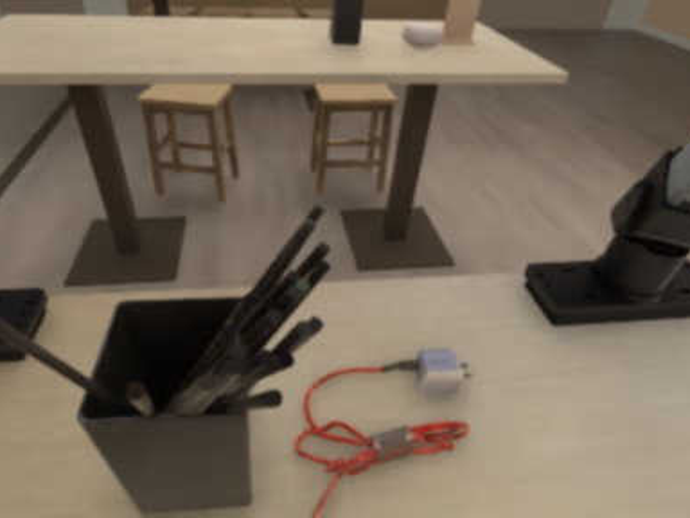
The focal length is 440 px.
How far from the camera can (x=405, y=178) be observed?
1.635 metres

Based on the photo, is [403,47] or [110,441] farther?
[403,47]

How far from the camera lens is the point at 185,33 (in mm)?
1298

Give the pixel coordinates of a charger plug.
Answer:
[433, 373]

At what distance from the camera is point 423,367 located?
39.5 cm

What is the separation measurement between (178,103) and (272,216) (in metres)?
0.578

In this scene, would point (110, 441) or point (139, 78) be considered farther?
point (139, 78)

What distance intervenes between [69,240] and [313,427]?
1686mm

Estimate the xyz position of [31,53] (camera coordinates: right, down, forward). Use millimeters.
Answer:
(-792, -520, 1065)

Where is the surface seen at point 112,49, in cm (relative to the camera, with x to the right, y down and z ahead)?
(-61.5, -55.3, 112.9)

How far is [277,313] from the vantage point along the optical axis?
0.595 ft

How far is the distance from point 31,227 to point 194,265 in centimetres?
72.7

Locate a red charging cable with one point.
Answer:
[387, 441]

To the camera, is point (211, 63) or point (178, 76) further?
point (211, 63)

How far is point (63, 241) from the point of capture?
165.0cm

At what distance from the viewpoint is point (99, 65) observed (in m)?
1.024

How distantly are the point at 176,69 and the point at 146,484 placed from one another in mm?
1013

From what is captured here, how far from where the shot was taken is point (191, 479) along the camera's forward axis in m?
0.273

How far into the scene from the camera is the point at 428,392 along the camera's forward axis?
0.394 metres
